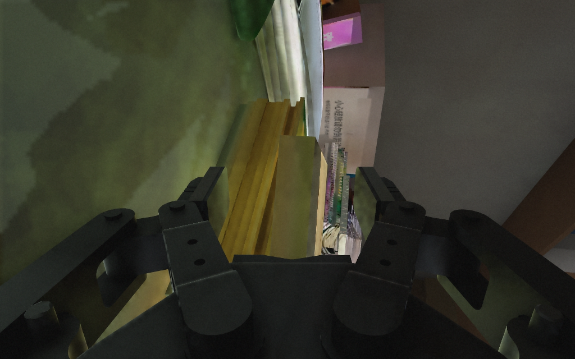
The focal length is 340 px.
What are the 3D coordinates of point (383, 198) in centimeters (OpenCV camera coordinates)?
(3.4, 0.7, 12.0)

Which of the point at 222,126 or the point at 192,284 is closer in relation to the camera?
the point at 192,284

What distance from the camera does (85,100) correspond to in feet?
0.386

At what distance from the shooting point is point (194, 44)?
7.72 inches

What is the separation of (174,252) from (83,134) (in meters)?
0.067

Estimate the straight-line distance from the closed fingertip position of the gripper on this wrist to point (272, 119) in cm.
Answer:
12.3

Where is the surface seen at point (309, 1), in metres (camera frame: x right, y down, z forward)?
(0.025, -0.209, 0.400)

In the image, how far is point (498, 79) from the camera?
144.5 centimetres

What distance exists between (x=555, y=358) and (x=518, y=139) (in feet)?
6.452

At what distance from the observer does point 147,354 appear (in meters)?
0.061

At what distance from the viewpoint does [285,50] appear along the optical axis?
348mm

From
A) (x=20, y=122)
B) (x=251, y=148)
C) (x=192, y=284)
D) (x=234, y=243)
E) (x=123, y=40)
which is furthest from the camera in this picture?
(x=251, y=148)

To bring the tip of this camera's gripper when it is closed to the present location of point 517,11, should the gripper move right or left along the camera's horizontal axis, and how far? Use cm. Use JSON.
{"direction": "right", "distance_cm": 82.5}

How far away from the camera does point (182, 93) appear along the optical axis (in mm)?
186

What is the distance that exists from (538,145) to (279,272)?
6.738 feet

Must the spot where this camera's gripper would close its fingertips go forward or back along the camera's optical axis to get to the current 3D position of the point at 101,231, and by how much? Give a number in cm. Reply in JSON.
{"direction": "back", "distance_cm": 5.7}

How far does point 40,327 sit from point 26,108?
2.43 inches

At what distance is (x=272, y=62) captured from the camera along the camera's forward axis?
355 mm

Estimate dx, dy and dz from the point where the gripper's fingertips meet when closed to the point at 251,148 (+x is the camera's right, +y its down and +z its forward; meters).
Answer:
(-0.028, -0.026, 0.090)

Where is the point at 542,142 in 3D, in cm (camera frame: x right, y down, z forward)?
(126.3, -18.2, 168.0)

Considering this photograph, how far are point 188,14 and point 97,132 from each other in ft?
0.318

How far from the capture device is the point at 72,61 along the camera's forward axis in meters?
0.111

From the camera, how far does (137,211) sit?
0.152 meters

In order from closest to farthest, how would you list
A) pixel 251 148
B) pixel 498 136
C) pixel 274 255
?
1. pixel 274 255
2. pixel 251 148
3. pixel 498 136

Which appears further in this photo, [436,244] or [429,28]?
[429,28]

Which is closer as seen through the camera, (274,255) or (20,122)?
(20,122)

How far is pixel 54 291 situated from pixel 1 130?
0.153 feet
